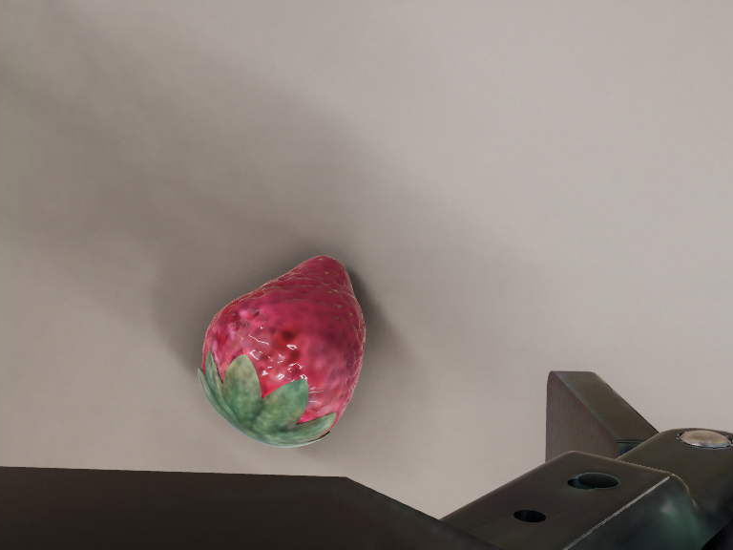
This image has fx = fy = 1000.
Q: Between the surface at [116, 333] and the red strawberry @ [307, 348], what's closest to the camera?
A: The red strawberry @ [307, 348]
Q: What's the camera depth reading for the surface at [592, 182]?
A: Roughly 20.8 centimeters
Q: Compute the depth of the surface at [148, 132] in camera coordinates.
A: Roughly 20.3 centimeters
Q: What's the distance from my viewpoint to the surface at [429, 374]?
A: Roughly 21.4 centimeters
